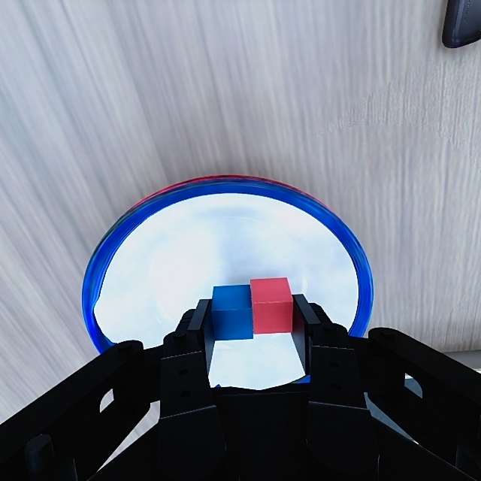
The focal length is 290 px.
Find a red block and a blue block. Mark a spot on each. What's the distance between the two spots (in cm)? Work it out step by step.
Red block: pixel (270, 313), depth ≈ 14.1 cm
Blue block: pixel (229, 309), depth ≈ 14.1 cm
Gap in the image plane ≈ 2.0 cm
Depth gap = 14.1 - 14.1 = 0.0 cm
Total distance = sqrt(gap in the image plane^2 + depth gap^2) = sqrt(2.0^2 + 0.0^2) = 2.0 cm
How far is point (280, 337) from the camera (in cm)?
18.8
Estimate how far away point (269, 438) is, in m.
0.063
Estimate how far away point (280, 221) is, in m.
0.151
